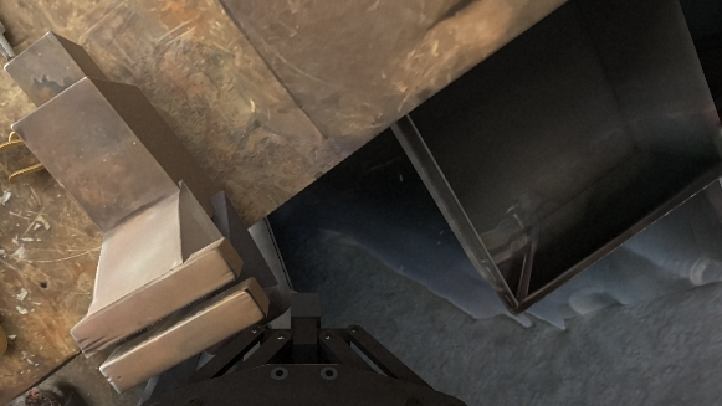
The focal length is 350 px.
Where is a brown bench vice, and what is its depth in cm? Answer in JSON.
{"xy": [152, 242], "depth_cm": 24.3}
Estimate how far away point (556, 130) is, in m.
0.51
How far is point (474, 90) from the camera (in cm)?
48.8
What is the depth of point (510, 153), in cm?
51.3
